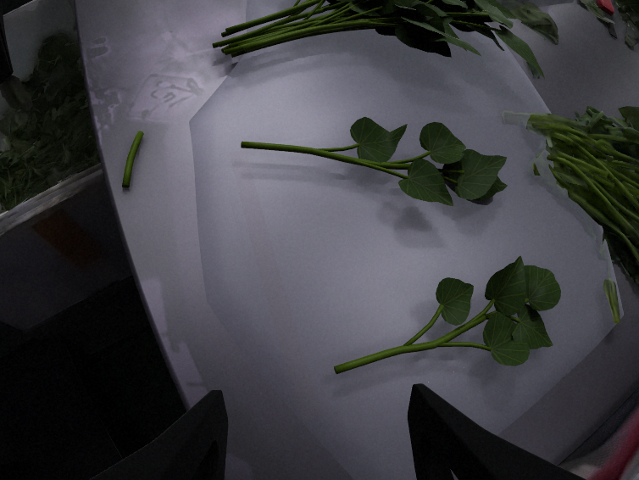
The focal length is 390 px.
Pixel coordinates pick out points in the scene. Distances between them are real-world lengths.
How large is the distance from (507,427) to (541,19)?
54.3cm

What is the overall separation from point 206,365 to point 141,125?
0.20 metres

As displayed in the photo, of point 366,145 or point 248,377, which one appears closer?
point 248,377

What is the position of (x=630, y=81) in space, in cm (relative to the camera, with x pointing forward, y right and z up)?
(45.9, 50.1, 26.1)

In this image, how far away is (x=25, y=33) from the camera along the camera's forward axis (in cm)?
68.3

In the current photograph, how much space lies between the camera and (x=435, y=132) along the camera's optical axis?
0.29 metres

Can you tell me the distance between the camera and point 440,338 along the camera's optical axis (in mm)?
229

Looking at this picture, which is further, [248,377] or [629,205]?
[629,205]

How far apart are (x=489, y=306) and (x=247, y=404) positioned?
16.5 centimetres

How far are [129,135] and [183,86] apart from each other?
66mm

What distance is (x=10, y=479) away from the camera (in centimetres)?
52.5

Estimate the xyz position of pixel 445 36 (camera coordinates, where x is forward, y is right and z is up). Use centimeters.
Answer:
(31.7, 11.6, 18.8)

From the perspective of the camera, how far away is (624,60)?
19.25 inches

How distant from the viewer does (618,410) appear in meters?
0.21

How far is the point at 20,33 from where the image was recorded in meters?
0.68

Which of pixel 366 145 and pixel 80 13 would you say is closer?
pixel 366 145

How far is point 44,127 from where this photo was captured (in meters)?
0.78

